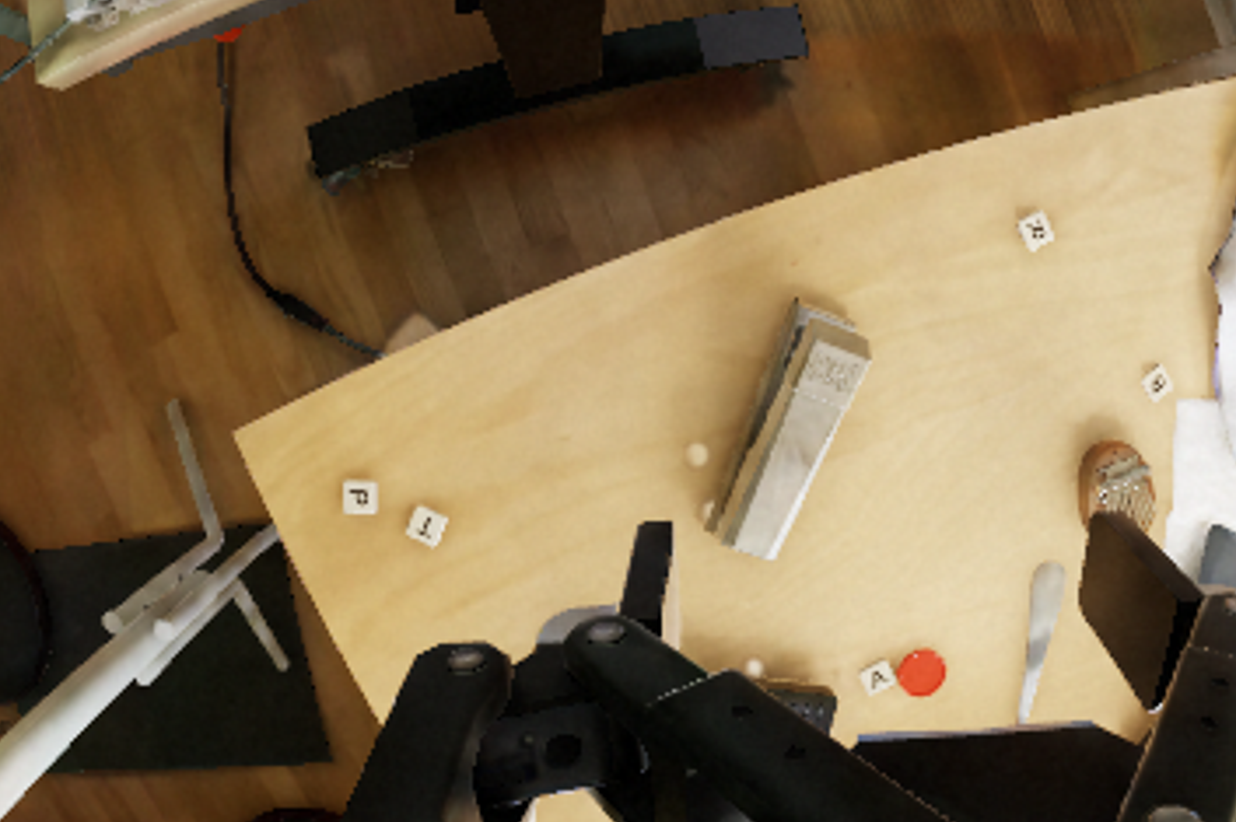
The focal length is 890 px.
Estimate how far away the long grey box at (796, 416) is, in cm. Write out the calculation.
Actual span ≈ 13.7 cm
Edge pixels: (742, 552), (837, 315)
Span in pixels = √((837 − 742)² + (552 − 315)²) = 255 px
Depth = focal length × actual span ÷ span in pixels = 890 × 13.7 ÷ 255 = 47.8 cm
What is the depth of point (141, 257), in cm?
103.3
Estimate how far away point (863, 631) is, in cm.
53.1
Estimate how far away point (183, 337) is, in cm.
107.8
